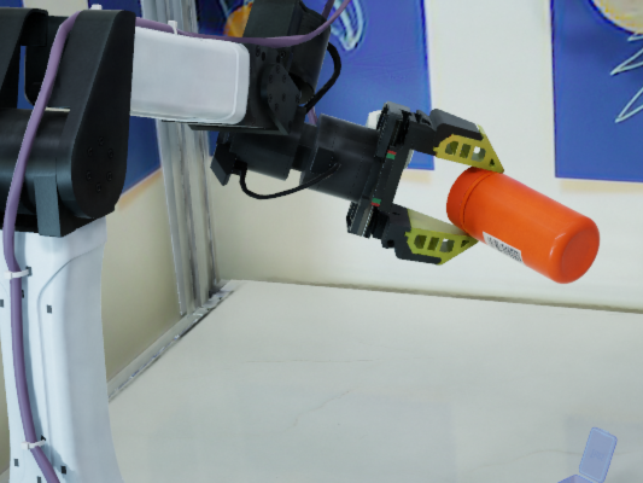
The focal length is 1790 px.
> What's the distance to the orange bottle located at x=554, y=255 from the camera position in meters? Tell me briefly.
1.3 m.
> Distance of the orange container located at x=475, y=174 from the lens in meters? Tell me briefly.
1.3 m.
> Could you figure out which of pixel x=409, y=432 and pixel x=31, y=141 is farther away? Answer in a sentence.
Pixel x=409, y=432 sits farther back.
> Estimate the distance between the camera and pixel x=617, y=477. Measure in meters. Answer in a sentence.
Pixel x=617, y=477 sits about 1.4 m away.
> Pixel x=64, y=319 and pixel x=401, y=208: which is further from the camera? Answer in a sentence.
My answer is pixel x=401, y=208.
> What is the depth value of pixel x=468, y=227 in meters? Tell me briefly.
Depth: 1.3 m.
